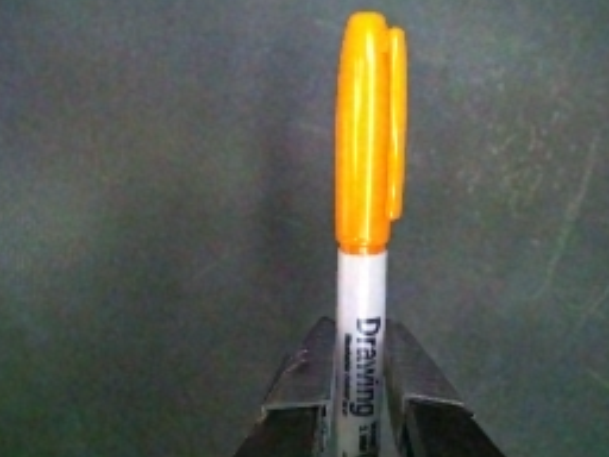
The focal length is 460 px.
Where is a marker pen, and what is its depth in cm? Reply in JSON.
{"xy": [350, 401], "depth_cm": 11.7}
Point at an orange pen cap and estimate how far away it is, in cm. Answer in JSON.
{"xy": [374, 72], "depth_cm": 9.6}
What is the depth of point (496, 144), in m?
0.188
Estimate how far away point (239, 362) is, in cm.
21.5
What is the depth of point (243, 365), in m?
0.215
